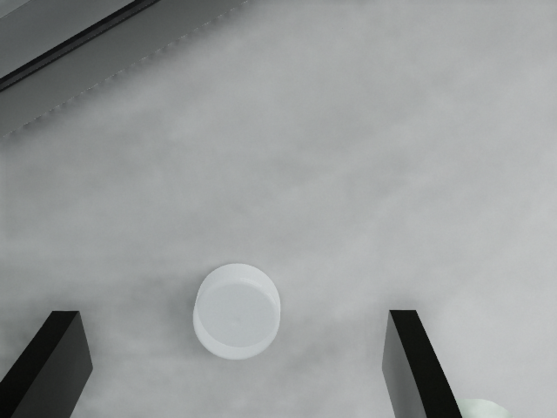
**Question:** How long would a straight line from the spot at 24,66 to the white bottle lid near 250,294 be? Don't use digits.
**Answer:** Eight centimetres.

**Question:** Estimate the camera's range to the white bottle lid near 250,294. Don't use digits.
**Answer:** Thirteen centimetres.

**Question:** camera to the spot at 311,144 longer than camera to the spot at 113,37?
**Answer:** Yes.

